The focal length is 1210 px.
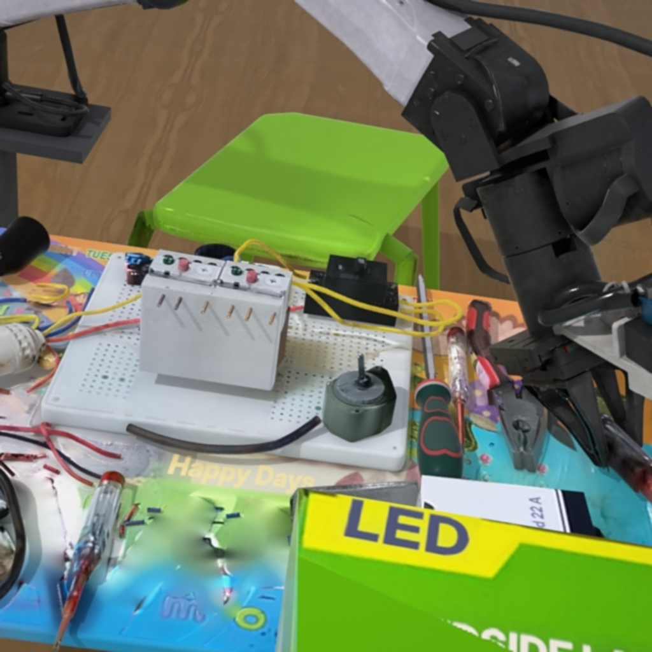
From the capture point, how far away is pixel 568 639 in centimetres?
48.3

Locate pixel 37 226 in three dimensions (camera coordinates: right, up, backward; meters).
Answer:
(-0.223, 0.077, -0.941)

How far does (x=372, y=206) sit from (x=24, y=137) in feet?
1.161

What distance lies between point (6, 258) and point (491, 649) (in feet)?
1.846

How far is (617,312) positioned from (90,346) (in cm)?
36.2

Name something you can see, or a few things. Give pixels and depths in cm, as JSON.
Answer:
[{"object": "small clear tester screwdriver", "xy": [457, 371], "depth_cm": 88.4}, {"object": "small motor", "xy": [370, 406], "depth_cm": 79.7}, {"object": "white lamp socket", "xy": [16, 353], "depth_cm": 82.4}]

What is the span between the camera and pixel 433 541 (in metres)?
0.518

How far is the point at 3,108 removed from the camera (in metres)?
1.105

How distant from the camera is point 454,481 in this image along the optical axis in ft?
2.198

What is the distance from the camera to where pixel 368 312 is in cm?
90.3

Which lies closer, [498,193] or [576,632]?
[576,632]

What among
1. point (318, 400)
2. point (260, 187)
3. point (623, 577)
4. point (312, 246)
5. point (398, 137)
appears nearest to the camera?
point (623, 577)

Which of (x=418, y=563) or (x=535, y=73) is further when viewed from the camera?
(x=535, y=73)

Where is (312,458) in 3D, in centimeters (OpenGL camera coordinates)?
(-0.9, -8.8, -80.5)

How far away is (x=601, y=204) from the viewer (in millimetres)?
736

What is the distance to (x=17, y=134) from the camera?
1.090 m

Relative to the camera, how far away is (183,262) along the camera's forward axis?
78.4 centimetres

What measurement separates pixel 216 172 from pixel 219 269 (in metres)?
0.478
